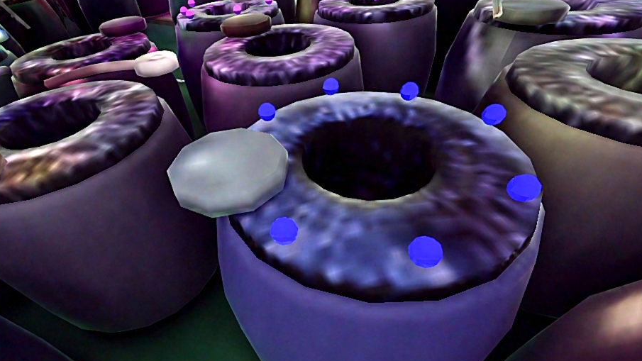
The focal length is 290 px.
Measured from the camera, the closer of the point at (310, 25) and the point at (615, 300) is the point at (615, 300).
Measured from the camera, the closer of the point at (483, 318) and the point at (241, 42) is the point at (483, 318).
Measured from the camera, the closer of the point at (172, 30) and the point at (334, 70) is the point at (334, 70).
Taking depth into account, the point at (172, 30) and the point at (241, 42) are 26.9 cm apart.
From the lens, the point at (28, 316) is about 6.7 cm away.
